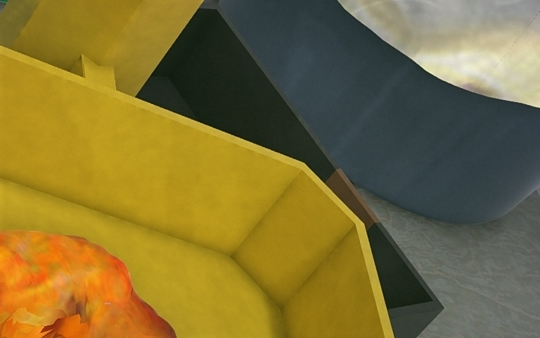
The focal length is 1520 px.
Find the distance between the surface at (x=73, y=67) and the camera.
Measured from the camera, the surface at (x=73, y=67) is 33.4 cm away.

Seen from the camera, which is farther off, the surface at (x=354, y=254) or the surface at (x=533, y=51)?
Of the pair the surface at (x=354, y=254) and the surface at (x=533, y=51), the one farther out is the surface at (x=533, y=51).

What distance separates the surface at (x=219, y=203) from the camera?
The surface at (x=219, y=203) sits 34.6 cm from the camera.

